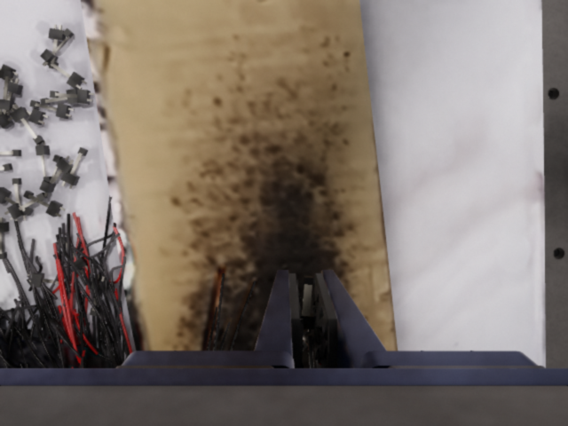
the loose black components near [40, 115] depth: 9 inches.
true distance the spot at pixel [374, 353] to the small black component near [63, 108]: 8 inches.
camera-to-small black component near [63, 108] distance: 9 inches.
the spot at pixel [50, 153] or the spot at pixel [374, 353] in front: The spot at pixel [374, 353].
distance camera to the spot at pixel [321, 131]: 9 inches.
